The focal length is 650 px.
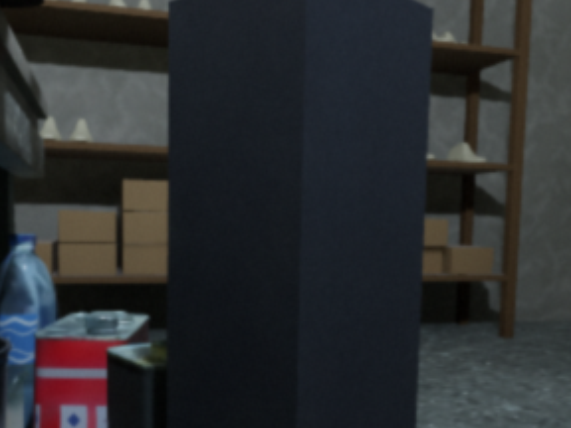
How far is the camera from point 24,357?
766mm

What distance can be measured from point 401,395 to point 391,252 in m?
0.112

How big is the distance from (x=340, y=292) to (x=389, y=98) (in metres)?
0.143

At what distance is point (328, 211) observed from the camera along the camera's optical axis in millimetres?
421

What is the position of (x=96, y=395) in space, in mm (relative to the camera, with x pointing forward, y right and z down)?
(679, -203, 195)

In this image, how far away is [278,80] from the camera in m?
0.419

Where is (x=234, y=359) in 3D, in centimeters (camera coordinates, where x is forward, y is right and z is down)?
(44.4, -3.5, 10.2)

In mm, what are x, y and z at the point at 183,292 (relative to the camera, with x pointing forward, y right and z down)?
(486, -77, 60)

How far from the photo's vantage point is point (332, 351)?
0.426 metres

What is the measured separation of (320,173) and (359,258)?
0.231ft

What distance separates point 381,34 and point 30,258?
536mm

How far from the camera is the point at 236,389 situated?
0.442 meters

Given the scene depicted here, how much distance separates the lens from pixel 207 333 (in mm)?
465

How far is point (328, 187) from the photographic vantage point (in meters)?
0.421

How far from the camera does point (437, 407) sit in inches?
54.85

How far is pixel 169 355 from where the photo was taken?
1.632 ft

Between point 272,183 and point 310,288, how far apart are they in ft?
0.235
